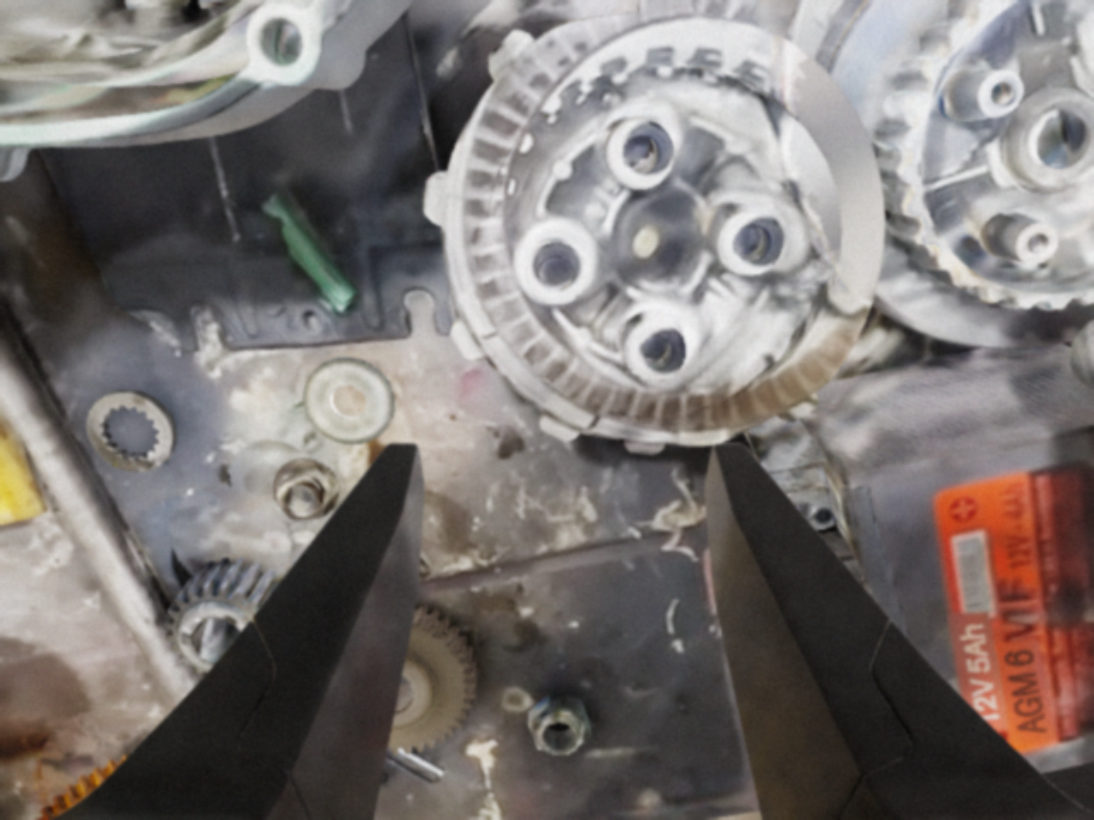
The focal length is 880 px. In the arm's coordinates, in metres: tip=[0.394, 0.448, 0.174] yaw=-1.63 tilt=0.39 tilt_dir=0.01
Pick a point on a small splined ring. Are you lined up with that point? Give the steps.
Small splined ring: at (147, 404)
Where the gripper would land: (568, 288)
Error right in the image ≈ -0.134 m
Error up in the image ≈ -0.046 m
Image right, in the arm's axes = (cos(yaw), sin(yaw)) = (cos(-1.63), sin(-1.63)) = (-0.059, -0.998)
Image up, in the arm's axes = (-sin(yaw), cos(yaw)) = (0.998, -0.059)
Move = error right × image right + error up × image up = -0.134 × (-0.059, -0.998) + (-0.046) × (0.998, -0.059) = (-0.038, 0.136) m
Target = tip + move = (0.394, 0.448) + (-0.038, 0.136) = (0.356, 0.584) m
Length of the move = √((-0.038)² + 0.136²) = 0.141 m
Lined up (within 0.02 m)? 0.141 ≥ 0.02, so no
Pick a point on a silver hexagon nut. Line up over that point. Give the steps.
Silver hexagon nut: at (558, 713)
Where the gripper would land: (568, 288)
Error right in the image ≈ -0.003 m
Error up in the image ≈ -0.159 m
Image right, in the arm's axes = (cos(yaw), sin(yaw)) = (cos(-1.63), sin(-1.63)) = (-0.059, -0.998)
Image up, in the arm's axes = (-sin(yaw), cos(yaw)) = (0.998, -0.059)
Move = error right × image right + error up × image up = -0.003 × (-0.059, -0.998) + (-0.159) × (0.998, -0.059) = (-0.159, 0.012) m
Target = tip + move = (0.394, 0.448) + (-0.159, 0.012) = (0.235, 0.460) m
Length of the move = √((-0.159)² + 0.012²) = 0.159 m
Lined up before the move (within 0.02 m)? 0.159 ≥ 0.02, so no
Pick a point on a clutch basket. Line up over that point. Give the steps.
Clutch basket: at (741, 221)
Where the gripper would land: (568, 288)
Error right in the image ≈ 0.043 m
Error up in the image ≈ 0.018 m
Image right, in the arm's axes = (cos(yaw), sin(yaw)) = (cos(-1.63), sin(-1.63)) = (-0.059, -0.998)
Image up, in the arm's axes = (-sin(yaw), cos(yaw)) = (0.998, -0.059)
Move = error right × image right + error up × image up = 0.043 × (-0.059, -0.998) + 0.018 × (0.998, -0.059) = (0.015, -0.044) m
Target = tip + move = (0.394, 0.448) + (0.015, -0.044) = (0.409, 0.404) m
Length of the move = √(0.015² + (-0.044)²) = 0.046 m
Lined up before the move (within 0.02 m)? 0.046 ≥ 0.02, so no
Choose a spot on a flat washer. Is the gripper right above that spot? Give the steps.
Flat washer: at (376, 426)
Where the gripper would land: (568, 288)
Error right in the image ≈ -0.061 m
Error up in the image ≈ -0.053 m
Image right, in the arm's axes = (cos(yaw), sin(yaw)) = (cos(-1.63), sin(-1.63)) = (-0.059, -0.998)
Image up, in the arm's axes = (-sin(yaw), cos(yaw)) = (0.998, -0.059)
Move = error right × image right + error up × image up = -0.061 × (-0.059, -0.998) + (-0.053) × (0.998, -0.059) = (-0.049, 0.064) m
Target = tip + move = (0.394, 0.448) + (-0.049, 0.064) = (0.345, 0.512) m
Length of the move = √((-0.049)² + 0.064²) = 0.081 m
Lined up (within 0.02 m)? 0.081 ≥ 0.02, so no
